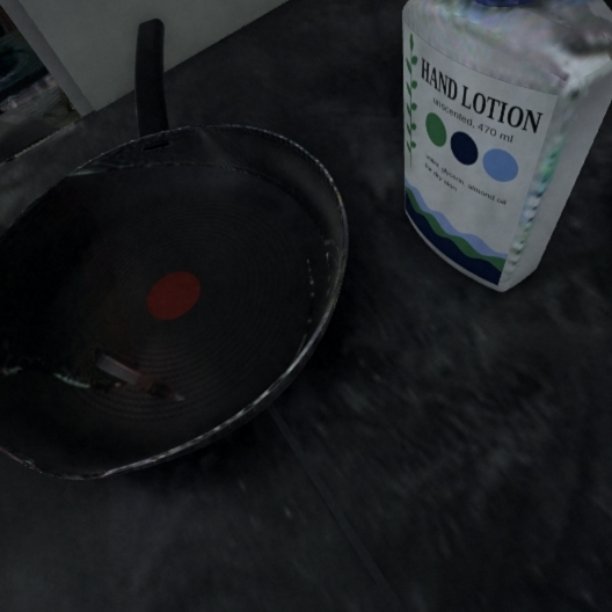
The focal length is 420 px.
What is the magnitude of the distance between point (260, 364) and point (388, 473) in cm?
10.1

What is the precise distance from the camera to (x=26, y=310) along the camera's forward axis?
12.90 inches

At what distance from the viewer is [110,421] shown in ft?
0.889

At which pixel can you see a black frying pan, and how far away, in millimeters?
[228, 249], 327 millimeters

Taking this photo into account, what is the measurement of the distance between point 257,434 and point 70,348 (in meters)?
0.162

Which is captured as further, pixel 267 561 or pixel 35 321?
pixel 35 321

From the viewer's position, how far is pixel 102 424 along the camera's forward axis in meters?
0.271

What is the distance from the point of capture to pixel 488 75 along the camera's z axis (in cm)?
16.8

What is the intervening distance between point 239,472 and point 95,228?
250mm

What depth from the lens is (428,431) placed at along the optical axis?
0.755ft

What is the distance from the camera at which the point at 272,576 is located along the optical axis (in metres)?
0.209

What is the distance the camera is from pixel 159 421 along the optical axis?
0.865 ft

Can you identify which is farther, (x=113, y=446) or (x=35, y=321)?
(x=35, y=321)

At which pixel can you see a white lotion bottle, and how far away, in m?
[555,79], 0.152 m

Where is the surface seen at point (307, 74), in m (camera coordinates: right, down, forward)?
(0.002, -0.230, 0.433)

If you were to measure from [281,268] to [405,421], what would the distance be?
0.138m

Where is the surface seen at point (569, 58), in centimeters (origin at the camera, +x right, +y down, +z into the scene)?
(9.1, -8.5, 15.0)

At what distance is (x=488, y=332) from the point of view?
253mm

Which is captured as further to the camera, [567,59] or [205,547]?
[205,547]
